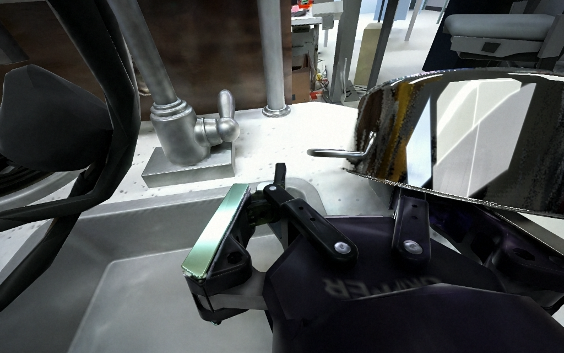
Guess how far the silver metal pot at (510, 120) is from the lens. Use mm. 82 mm
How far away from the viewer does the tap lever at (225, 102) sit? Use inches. 8.6 in
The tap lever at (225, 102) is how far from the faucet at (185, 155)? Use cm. 7.3 cm
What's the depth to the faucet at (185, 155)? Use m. 0.193 m
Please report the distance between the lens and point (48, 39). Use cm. 23.8 cm
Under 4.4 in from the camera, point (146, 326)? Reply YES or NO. NO
